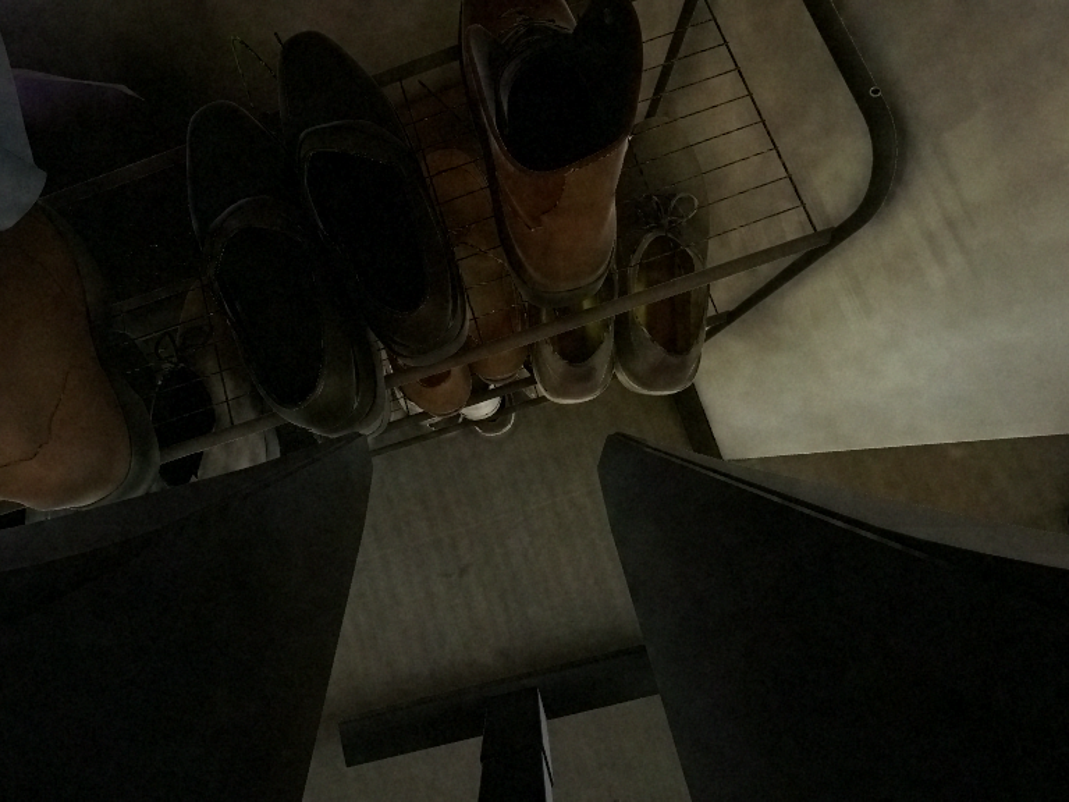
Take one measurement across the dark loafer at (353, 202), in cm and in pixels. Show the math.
Physical size ≈ 9.4 cm
Endpoints: (310, 219), (424, 175)
Size in pixels = √((424 - 310)² + (219 - 175)²) = 122 px
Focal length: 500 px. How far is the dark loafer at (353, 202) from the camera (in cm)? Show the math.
Depth = focal length · physical size / size in pixels = 500 · 9.4 / 122 = 38.5 cm
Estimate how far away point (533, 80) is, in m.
0.402
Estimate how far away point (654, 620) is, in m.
0.076
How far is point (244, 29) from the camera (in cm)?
62.6
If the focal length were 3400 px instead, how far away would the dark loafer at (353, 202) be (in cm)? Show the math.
Depth = focal length · physical size / size in pixels = 3400 · 9.4 / 122 = 262.0 cm
